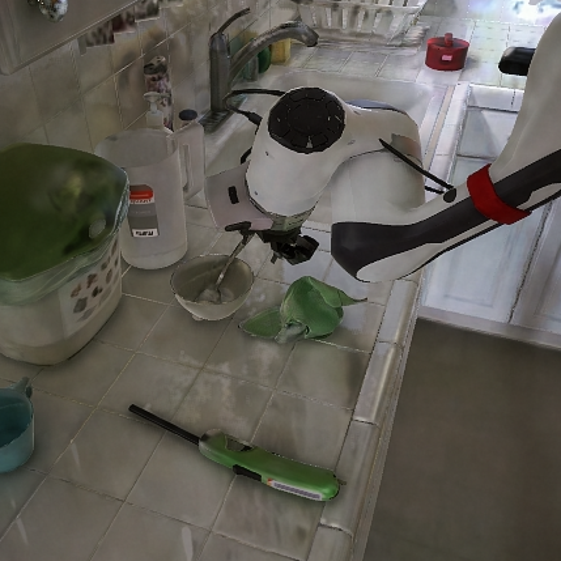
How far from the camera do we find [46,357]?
84.9cm

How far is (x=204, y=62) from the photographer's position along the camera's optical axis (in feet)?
4.943

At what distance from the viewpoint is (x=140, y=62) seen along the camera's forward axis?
122.2 cm

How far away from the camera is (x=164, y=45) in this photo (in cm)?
129.9

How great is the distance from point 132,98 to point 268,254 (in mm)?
441

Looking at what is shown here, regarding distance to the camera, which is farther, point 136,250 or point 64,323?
point 136,250

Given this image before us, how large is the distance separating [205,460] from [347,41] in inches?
62.28

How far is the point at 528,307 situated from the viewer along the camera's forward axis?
206.9cm

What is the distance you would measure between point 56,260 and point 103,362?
19.5cm

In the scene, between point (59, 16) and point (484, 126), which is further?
point (484, 126)

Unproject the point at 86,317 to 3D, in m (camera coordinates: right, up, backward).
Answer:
(-0.278, -0.053, -0.864)

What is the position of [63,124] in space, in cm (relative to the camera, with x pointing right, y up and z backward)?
(-36.9, 26.4, -102.7)

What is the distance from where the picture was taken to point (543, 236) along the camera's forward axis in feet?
6.240

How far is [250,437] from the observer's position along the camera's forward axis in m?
0.781

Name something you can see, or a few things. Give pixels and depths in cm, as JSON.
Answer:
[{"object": "grey spoon", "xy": [212, 298], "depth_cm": 96.5}, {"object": "bowl", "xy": [239, 277], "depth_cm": 98.0}, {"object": "dish rack", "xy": [386, 25], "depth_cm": 186.4}, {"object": "red container", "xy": [450, 49], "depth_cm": 174.1}, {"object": "bin", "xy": [60, 207], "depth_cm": 80.6}]

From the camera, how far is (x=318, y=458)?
2.488ft

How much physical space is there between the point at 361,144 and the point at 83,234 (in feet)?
1.304

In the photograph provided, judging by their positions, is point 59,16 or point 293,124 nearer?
point 59,16
